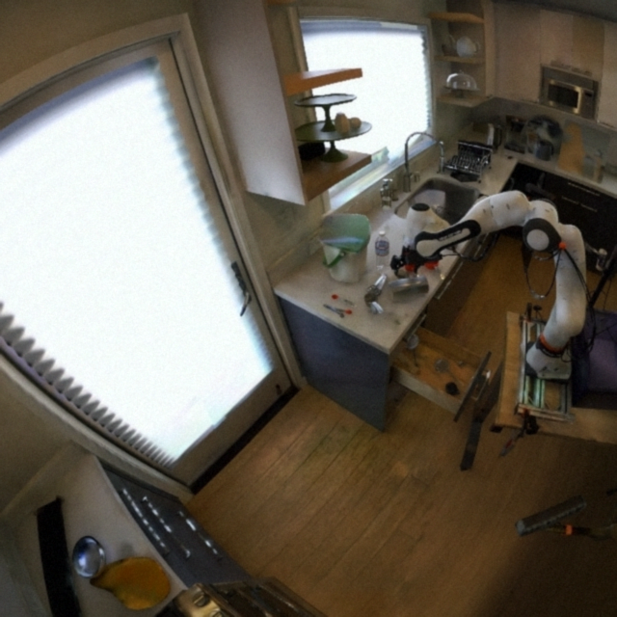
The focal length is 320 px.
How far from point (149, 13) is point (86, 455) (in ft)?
5.238

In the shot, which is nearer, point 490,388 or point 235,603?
point 235,603

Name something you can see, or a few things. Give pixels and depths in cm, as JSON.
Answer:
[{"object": "kitchen cabinet drawers", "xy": [422, 386], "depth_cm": 126.6}, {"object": "bin", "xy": [344, 239], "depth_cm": 127.2}, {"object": "black slab", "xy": [48, 526], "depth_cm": 73.8}, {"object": "dish rack", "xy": [471, 157], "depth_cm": 214.6}, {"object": "small shiny metal dish", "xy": [91, 555], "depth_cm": 68.4}]

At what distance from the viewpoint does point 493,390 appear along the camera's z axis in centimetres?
130.2

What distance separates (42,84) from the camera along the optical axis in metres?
0.471

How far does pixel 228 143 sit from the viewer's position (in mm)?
1006

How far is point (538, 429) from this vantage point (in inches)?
36.90

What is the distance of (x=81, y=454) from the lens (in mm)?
976

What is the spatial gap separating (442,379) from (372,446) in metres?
0.696

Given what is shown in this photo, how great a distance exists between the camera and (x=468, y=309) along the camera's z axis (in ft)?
7.667

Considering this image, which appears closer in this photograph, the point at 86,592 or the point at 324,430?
the point at 86,592

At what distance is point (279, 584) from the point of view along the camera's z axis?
1.161 m

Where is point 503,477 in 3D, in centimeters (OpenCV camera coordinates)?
(113.4, 98.3, 142.9)

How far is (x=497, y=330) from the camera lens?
7.041 feet

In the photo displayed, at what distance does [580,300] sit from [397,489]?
135.8 cm

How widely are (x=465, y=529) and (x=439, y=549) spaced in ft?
0.583

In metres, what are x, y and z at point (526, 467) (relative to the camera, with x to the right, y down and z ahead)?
(1.302, 0.946, 1.425)

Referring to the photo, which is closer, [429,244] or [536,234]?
[536,234]
